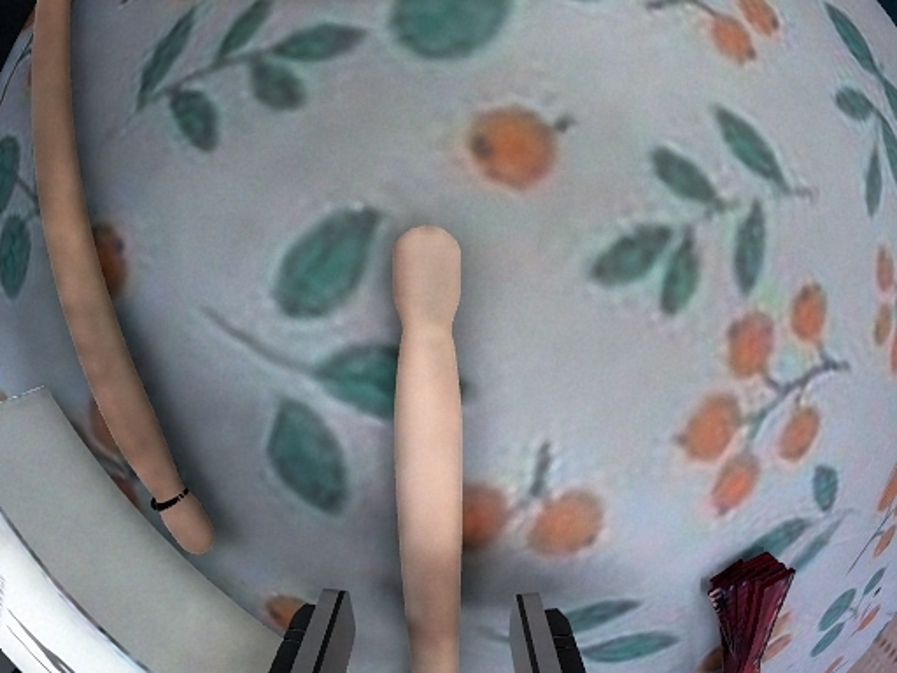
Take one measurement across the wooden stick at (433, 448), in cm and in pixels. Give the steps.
Physical size ≈ 1.5 cm
Endpoints: (394, 449), (462, 448)
Size in the image = √((462 - 394)² + (449 - 448)²) = 68 px
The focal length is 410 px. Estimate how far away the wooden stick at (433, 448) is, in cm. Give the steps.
Depth = focal length × physical size / size in the image = 410 × 1.5 / 68 = 9.0 cm
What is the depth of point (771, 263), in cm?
9.6
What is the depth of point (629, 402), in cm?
10.2
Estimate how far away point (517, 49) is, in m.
0.087
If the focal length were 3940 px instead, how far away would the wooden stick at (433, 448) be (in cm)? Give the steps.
Depth = focal length × physical size / size in the image = 3940 × 1.5 / 68 = 86.9 cm
